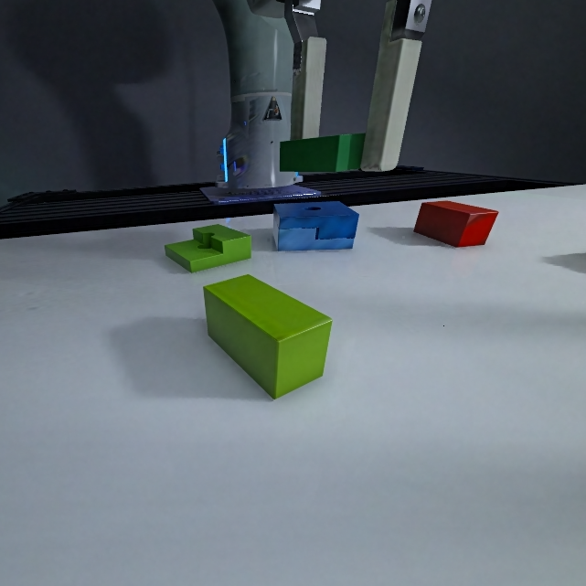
Is the light green block seen at [212, 244] less than 40 cm away from where the picture was taken? Format: JSON

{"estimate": true}

Along the optical axis, what's the offset from the dark green square block seen at [321, 154] to the point at [456, 200]? Report lengths in centimeters. Format: JSON

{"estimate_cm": 31.4}

Please tell me the depth of the point at [227, 406] as seen from the camera. Report lengths in centimeters. Format: JSON

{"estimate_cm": 10.7}

Any idea how far the point at [157, 401] is from the dark green square block seen at [321, 154]? Report lengths in centimeters. Format: JSON

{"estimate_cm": 19.3}

Could you estimate how far the blue square block seen at [326, 223] is from the camera? Report lengths in centimeters. Format: JSON

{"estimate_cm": 29.0}

Could you check which is nearer to the camera, the point at [181, 539] or the red block seen at [465, 232]? Format: JSON

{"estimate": "point at [181, 539]"}

What's the depth of the point at [157, 401] in this frame? Report lengths in centimeters. Format: JSON

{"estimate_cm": 10.4}

How much distance separates the camera from the point at [12, 41]? Report lengths in centimeters. Format: JSON

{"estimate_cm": 77.8}

